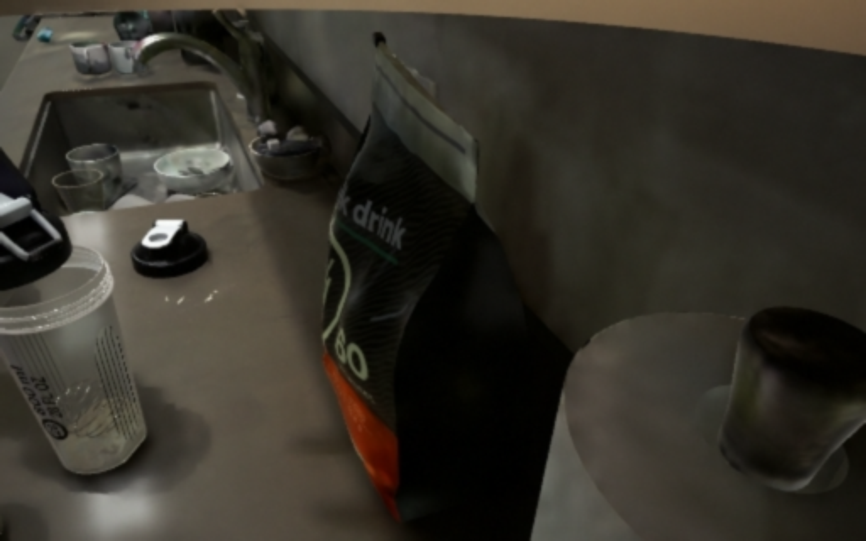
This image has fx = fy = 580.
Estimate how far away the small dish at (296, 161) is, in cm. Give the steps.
Actual size: about 11.4 cm
Edge pixels: (252, 155), (319, 155)
Apparent size = 319 - 252 = 67 px
Distance = focal length * actual size / apparent size = 580 * 11.4 / 67 = 98.7 cm
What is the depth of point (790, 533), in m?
0.147
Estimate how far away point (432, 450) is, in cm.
46.9
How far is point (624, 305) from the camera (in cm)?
43.8
